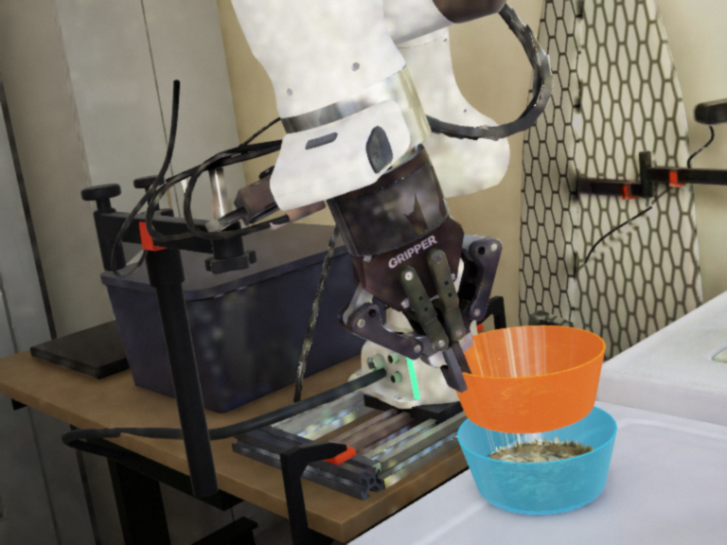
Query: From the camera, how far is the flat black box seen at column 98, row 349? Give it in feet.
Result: 6.0 ft from the camera.
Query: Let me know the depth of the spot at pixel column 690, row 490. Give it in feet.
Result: 2.1 ft.
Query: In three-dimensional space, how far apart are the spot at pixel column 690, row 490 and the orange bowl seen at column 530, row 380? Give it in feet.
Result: It comes to 0.5 ft.
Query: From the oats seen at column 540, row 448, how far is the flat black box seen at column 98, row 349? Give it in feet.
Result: ~4.2 ft
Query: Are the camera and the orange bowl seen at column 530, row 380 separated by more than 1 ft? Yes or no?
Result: yes
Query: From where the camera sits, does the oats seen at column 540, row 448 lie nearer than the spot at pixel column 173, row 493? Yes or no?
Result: yes
